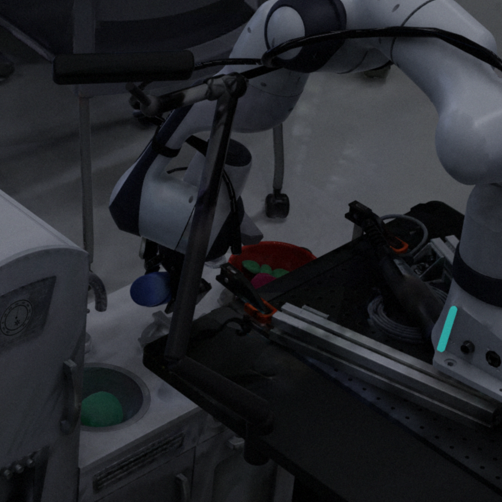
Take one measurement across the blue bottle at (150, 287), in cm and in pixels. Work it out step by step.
True span: about 5.2 cm
Endpoints: (149, 273), (152, 306)
Span in the image = sqrt((152 - 149)^2 + (306 - 273)^2) = 33 px
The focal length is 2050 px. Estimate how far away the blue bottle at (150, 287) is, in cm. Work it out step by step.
Depth = focal length * true span / span in the image = 2050 * 5.2 / 33 = 323.0 cm
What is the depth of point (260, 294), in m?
2.847
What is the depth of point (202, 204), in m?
2.559
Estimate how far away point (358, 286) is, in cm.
287.1
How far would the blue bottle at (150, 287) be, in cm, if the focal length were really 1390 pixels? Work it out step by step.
Depth = focal length * true span / span in the image = 1390 * 5.2 / 33 = 219.0 cm
